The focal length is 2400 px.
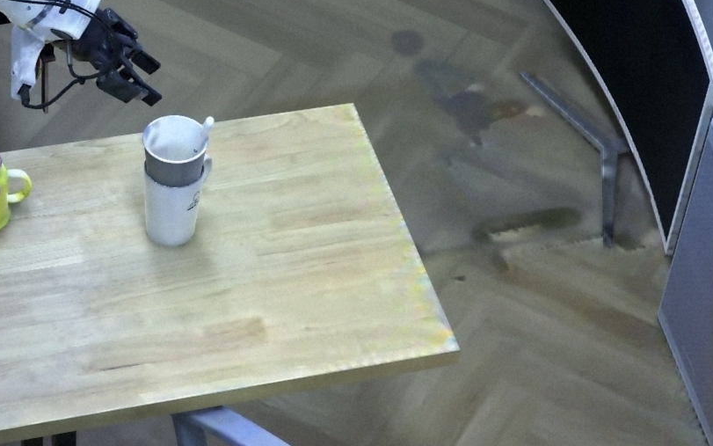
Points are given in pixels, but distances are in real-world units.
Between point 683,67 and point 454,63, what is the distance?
2.293 ft

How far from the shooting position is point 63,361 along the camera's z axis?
3.263 metres

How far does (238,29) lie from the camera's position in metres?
4.783

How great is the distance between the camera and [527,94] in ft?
15.521

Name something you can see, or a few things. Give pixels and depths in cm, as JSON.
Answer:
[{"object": "white mug", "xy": [173, 213], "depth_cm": 337.2}, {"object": "grey paper cup", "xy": [171, 152], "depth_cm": 339.1}, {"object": "monitor", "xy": [631, 55], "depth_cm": 444.6}]

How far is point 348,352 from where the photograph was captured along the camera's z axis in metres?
3.323

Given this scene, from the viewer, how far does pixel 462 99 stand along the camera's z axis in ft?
15.429

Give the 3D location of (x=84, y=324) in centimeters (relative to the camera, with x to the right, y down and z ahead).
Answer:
(-37.5, 13.9, 331.2)

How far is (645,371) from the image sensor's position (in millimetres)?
4258

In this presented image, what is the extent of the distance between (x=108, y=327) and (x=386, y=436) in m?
0.907

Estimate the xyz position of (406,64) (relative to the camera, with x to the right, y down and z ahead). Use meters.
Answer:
(0.099, -0.313, 4.758)

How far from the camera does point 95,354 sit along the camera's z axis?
3.276m

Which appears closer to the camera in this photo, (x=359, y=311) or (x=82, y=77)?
(x=82, y=77)

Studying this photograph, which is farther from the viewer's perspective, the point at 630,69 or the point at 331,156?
the point at 630,69

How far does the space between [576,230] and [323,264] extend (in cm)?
114.7

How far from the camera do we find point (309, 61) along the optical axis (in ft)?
15.545

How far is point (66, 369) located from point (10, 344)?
0.286 feet

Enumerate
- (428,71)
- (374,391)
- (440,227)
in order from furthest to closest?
(428,71)
(440,227)
(374,391)
